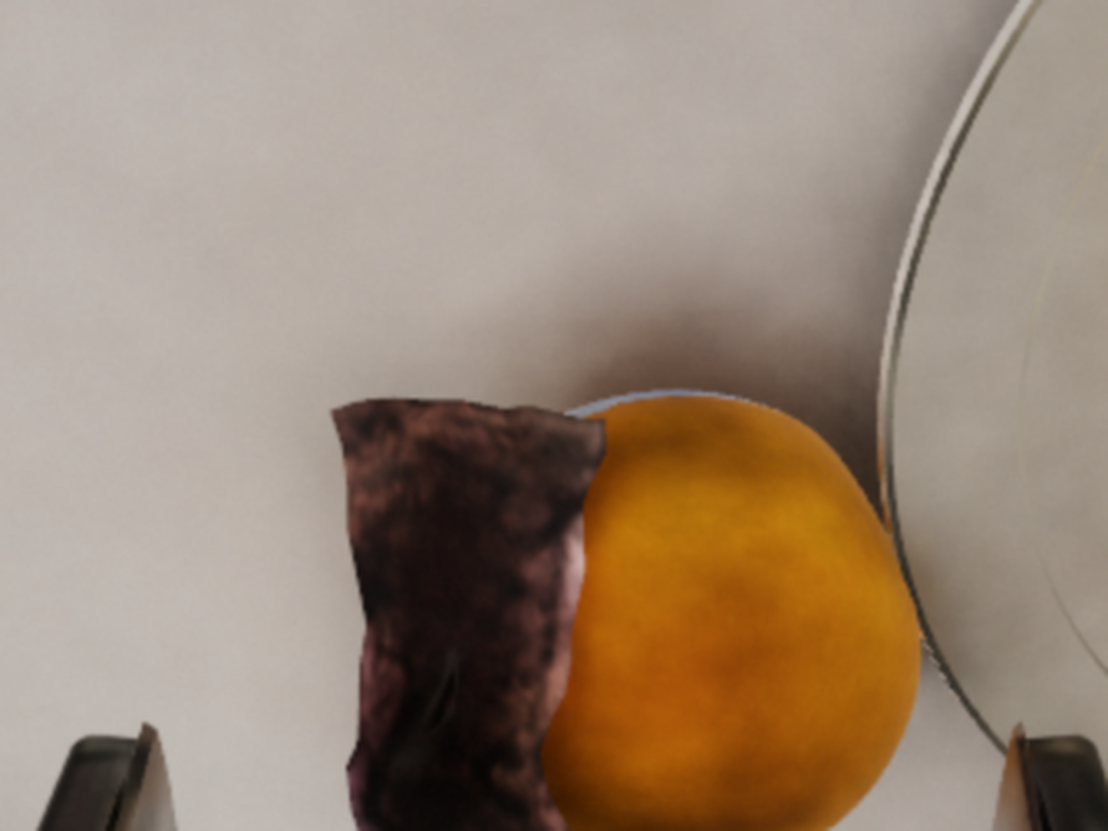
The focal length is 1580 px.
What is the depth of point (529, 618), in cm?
14.3
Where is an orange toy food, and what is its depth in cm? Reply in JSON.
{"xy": [713, 644], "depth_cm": 14.2}
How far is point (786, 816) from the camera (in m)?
0.155
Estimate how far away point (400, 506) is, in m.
0.151
